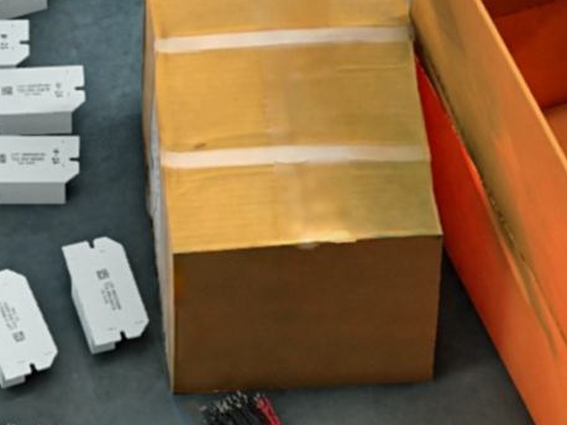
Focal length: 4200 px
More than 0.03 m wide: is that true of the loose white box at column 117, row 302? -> yep
